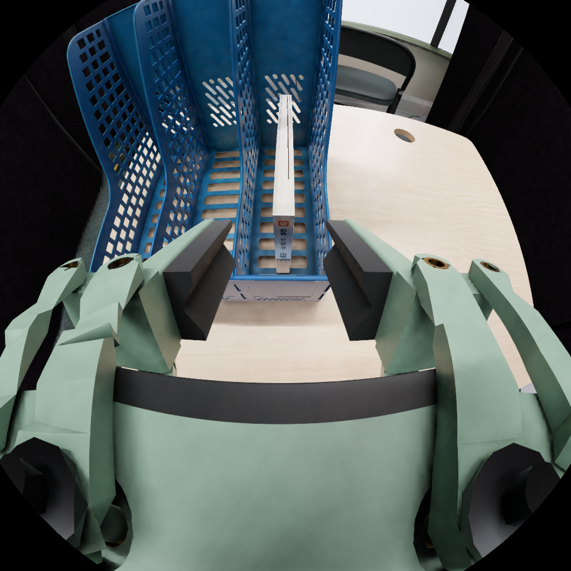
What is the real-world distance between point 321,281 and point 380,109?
5.859 feet

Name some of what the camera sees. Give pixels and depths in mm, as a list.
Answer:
- white picture book [281,248]: 206 mm

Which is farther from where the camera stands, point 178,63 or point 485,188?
point 485,188

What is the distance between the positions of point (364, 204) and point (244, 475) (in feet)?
1.14

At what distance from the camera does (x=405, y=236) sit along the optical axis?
29.9cm

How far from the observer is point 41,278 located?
70.7cm

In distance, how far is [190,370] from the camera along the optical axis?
0.811 ft

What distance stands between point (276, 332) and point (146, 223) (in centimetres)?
24.7

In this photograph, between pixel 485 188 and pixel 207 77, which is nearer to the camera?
pixel 207 77

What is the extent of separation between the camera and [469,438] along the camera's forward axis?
0.46 inches

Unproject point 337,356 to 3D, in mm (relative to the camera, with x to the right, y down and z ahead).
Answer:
(60, 82, 255)

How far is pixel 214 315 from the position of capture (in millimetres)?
69

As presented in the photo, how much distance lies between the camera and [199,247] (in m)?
0.06

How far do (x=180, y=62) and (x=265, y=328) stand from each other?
34.3 cm

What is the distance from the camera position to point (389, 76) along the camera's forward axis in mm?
1010

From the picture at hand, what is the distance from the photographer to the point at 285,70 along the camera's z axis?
0.20 meters

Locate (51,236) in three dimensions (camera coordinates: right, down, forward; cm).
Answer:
(-122.2, -25.8, 74.9)

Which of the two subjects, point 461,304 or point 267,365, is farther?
point 267,365
